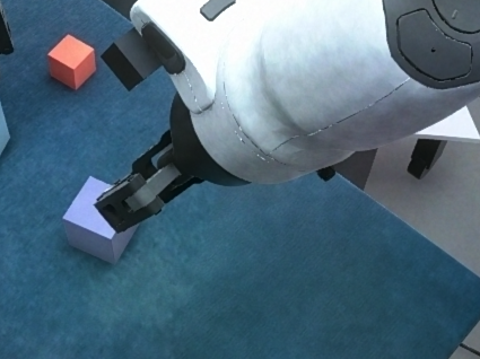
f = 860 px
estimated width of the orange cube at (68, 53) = 1.9in
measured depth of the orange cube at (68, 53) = 36.1in
